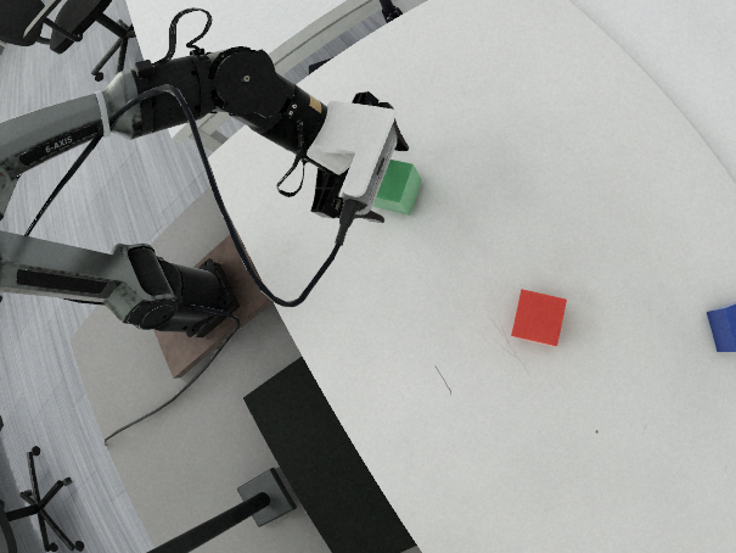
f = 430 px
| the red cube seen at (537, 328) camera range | 16.3 inches |
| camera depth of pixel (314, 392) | 22.5 inches |
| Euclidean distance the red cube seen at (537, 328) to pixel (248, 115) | 13.4 inches |
